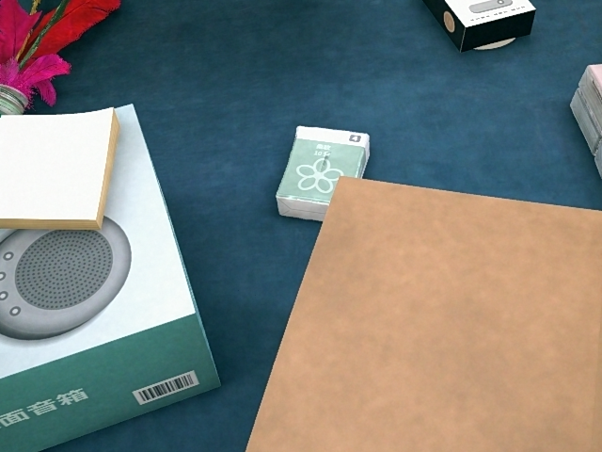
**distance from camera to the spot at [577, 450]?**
230 mm

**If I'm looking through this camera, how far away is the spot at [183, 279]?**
350 mm

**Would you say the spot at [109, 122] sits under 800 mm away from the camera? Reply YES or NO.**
YES

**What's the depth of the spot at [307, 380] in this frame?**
254 mm

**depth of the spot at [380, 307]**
270 mm

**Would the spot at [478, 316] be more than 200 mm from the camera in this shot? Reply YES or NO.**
YES

